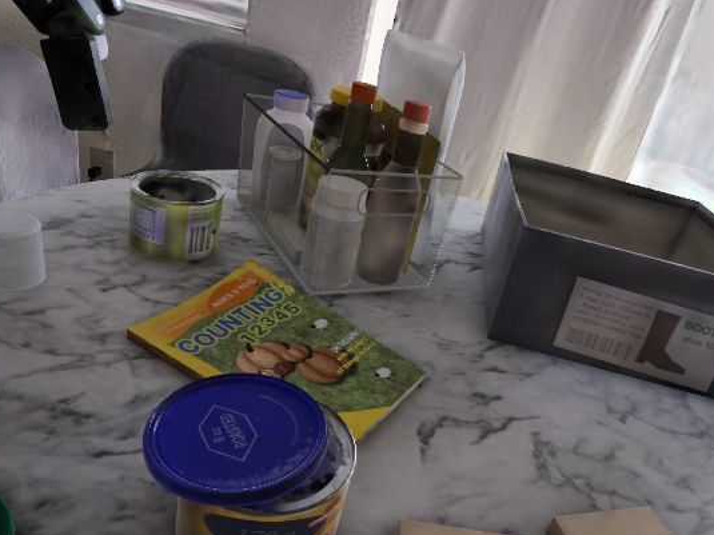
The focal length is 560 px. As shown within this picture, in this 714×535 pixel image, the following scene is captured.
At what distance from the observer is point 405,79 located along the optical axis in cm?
64.8

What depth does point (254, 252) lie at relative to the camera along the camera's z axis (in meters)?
0.60

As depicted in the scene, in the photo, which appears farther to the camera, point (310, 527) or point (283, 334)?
point (283, 334)

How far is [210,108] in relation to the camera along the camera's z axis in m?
1.63

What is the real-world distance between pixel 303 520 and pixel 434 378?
0.23 m

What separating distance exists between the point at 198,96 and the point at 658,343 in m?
1.44

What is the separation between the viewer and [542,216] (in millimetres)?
776

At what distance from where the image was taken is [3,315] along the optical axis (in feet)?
1.40

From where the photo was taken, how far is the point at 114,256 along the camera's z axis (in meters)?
0.53

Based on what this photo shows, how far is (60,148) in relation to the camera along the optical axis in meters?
1.10

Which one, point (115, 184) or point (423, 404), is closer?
point (423, 404)

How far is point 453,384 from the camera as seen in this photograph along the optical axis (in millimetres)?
454

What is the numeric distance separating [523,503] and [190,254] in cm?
36.8

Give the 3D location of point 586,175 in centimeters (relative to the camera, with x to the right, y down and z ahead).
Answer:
(30.9, -12.3, 74.7)

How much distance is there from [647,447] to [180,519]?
0.35m

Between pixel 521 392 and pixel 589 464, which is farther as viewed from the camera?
pixel 521 392

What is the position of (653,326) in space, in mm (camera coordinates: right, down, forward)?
(268, 53, 492)

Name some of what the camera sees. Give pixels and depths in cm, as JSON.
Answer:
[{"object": "dark box", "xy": [637, 270], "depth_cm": 47.6}, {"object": "blue lid", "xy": [226, 454], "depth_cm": 26.1}, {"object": "clear organizer tray", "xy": [282, 171], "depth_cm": 57.4}, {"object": "open green can", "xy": [166, 223], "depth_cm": 52.5}]
